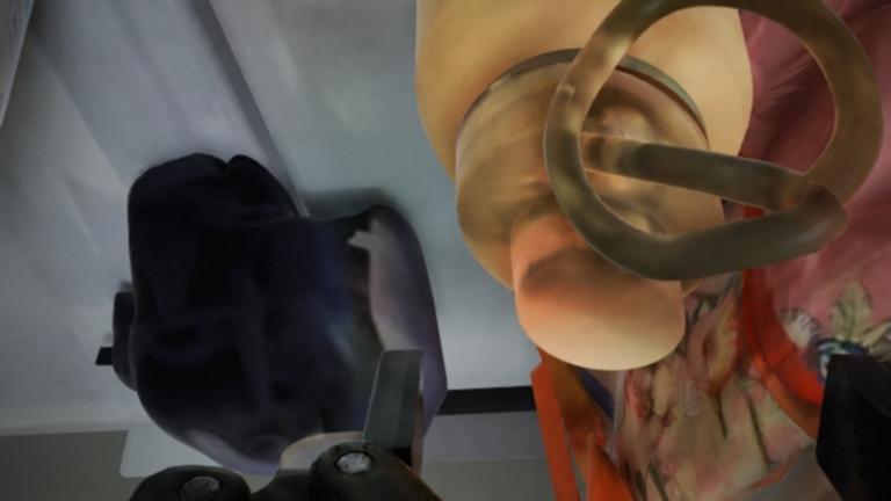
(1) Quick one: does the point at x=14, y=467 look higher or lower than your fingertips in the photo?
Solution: lower
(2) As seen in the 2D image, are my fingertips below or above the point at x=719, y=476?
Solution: above
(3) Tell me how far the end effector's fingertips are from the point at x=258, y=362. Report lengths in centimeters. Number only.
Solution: 34.4
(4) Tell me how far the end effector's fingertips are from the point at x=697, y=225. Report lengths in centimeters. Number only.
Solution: 4.6
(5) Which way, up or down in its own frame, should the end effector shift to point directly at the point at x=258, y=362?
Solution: down
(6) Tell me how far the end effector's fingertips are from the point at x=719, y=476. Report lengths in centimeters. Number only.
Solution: 11.9
